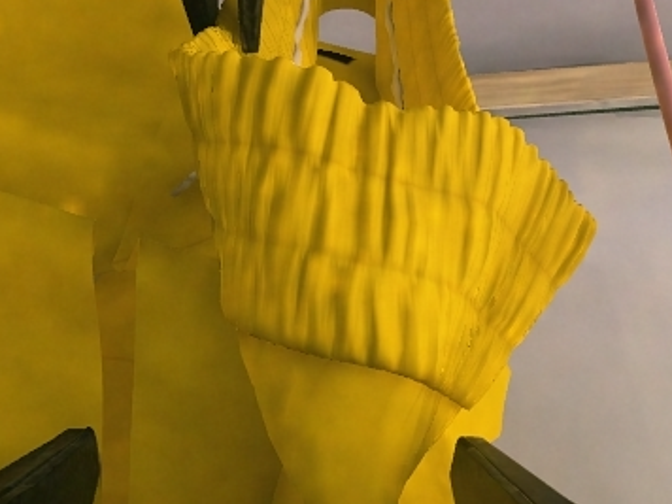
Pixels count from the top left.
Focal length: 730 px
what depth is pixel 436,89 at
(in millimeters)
317mm
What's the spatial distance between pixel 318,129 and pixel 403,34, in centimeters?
23.2cm
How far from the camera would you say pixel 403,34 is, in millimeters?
349mm
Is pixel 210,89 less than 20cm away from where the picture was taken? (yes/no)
yes
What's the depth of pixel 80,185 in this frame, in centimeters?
27.4cm
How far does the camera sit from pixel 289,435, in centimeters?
11.9cm
